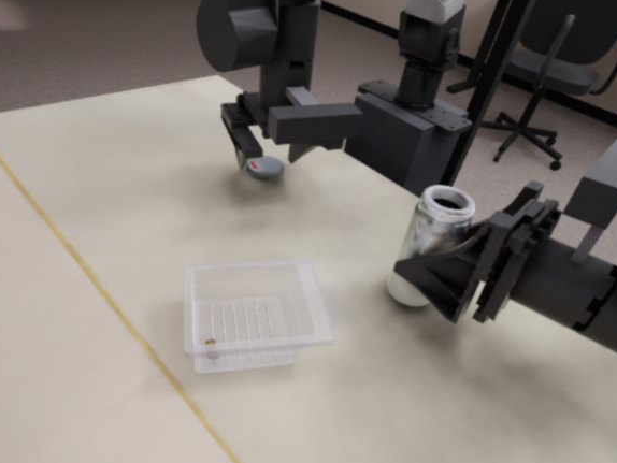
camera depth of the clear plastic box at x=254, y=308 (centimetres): 38.8
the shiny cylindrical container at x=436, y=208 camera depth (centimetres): 33.8
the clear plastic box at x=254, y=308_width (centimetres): 11.6
